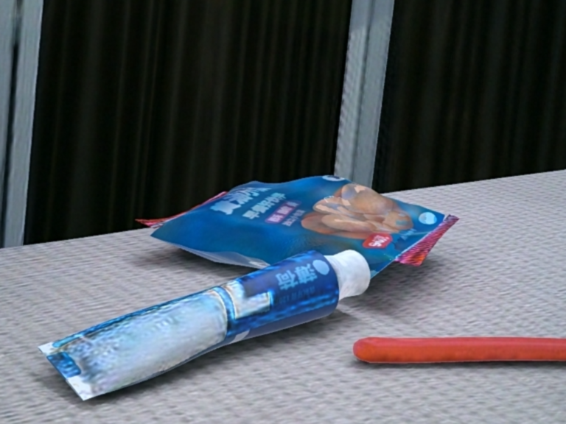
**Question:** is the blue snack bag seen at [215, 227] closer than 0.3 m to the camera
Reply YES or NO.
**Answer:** NO

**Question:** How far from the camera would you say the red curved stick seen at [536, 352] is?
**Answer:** about 0.60 m

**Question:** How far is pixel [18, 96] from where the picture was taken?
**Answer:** about 1.08 m

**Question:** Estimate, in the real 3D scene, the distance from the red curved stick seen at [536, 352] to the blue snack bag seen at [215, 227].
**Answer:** about 0.22 m

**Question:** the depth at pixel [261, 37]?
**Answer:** about 1.30 m

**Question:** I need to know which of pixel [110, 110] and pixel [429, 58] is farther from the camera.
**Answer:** pixel [429, 58]

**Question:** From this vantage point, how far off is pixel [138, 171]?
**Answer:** about 1.24 m

